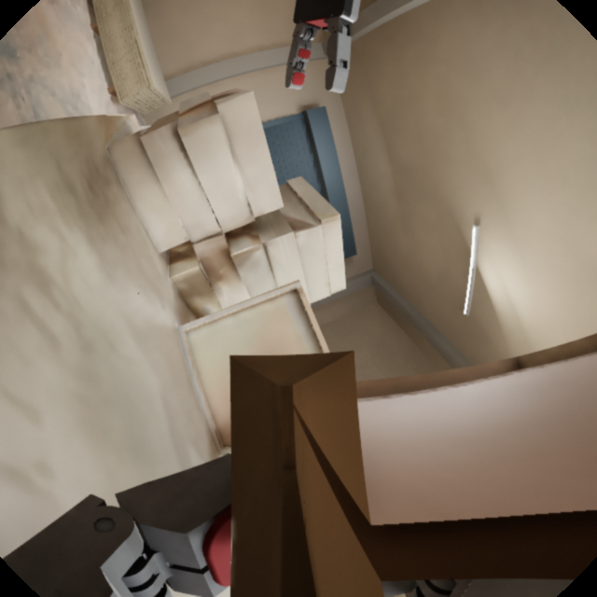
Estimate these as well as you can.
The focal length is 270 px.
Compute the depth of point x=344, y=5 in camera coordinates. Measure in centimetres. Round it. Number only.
27
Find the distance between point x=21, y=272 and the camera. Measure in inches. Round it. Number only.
5
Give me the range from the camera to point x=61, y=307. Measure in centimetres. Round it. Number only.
15
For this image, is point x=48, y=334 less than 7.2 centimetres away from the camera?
No
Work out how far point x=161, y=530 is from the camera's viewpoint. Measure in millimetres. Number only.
42
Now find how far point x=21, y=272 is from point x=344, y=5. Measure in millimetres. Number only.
584
